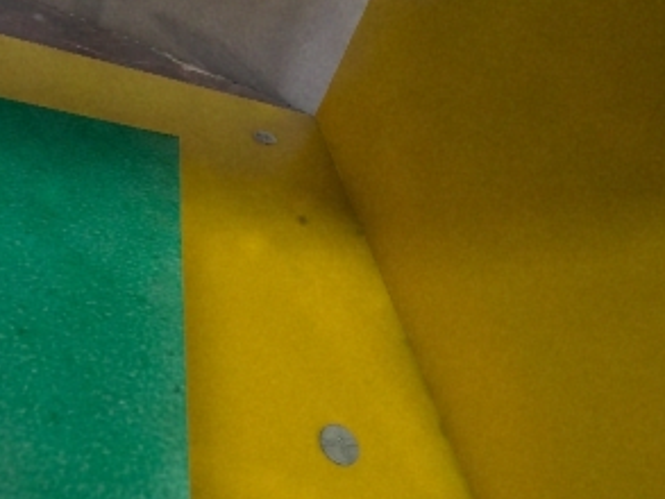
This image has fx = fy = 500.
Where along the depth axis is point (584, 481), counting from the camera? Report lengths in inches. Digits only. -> 4.0
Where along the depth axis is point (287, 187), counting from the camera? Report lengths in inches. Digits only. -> 7.2
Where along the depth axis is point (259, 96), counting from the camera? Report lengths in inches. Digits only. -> 10.4
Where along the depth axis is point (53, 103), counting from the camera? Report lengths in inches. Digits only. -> 6.2
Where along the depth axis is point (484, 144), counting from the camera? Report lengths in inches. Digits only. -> 5.4
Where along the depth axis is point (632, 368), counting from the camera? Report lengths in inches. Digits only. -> 3.8
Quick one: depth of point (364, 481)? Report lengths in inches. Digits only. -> 4.4
